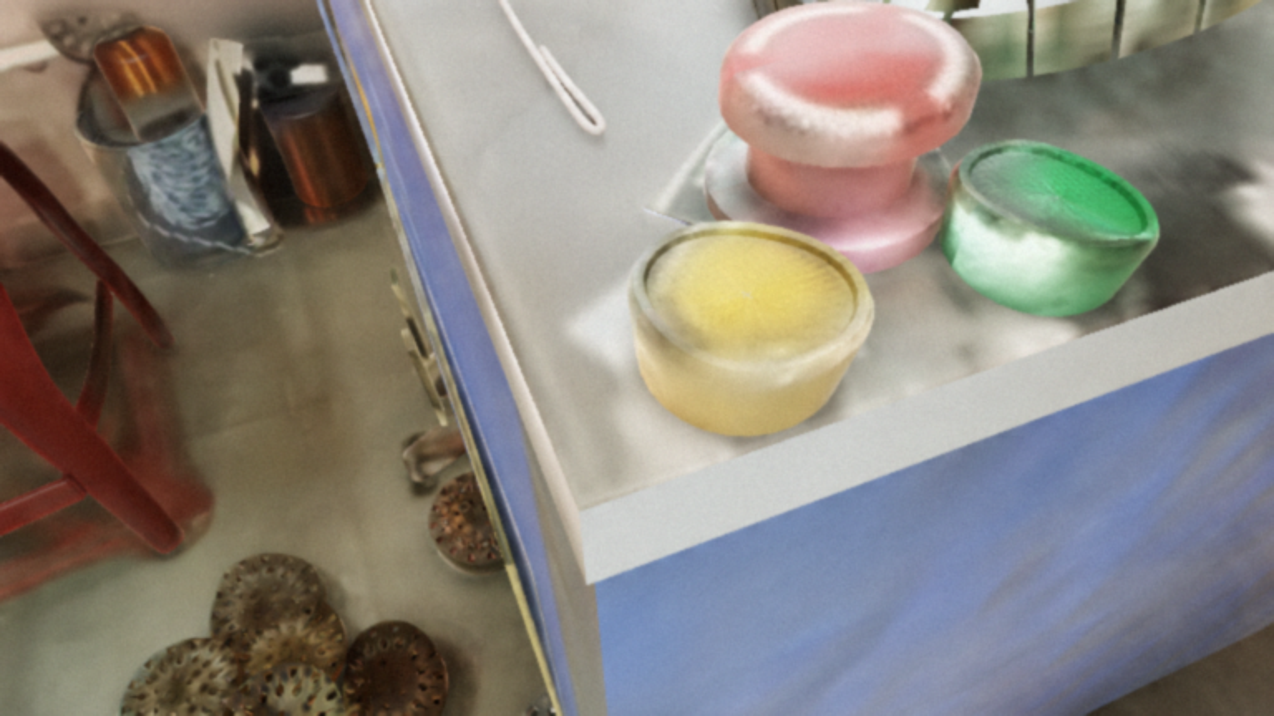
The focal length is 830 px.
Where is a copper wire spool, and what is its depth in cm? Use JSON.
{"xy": [151, 80], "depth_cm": 109.5}
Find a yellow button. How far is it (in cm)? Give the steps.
Pixel: (710, 353)
Endpoints: (632, 328), (870, 328)
Apparent size = 870 − 632 = 238 px
Real size ≈ 3.2 cm
Distance from the camera = focal length × real size ÷ apparent size = 830 × 3.2 ÷ 238 = 11.2 cm
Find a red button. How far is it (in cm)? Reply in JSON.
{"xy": [831, 173], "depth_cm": 13.0}
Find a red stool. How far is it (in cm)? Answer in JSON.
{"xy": [82, 463], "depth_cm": 84.4}
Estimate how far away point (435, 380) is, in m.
1.060
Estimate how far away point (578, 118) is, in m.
0.161
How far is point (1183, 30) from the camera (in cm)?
14.0
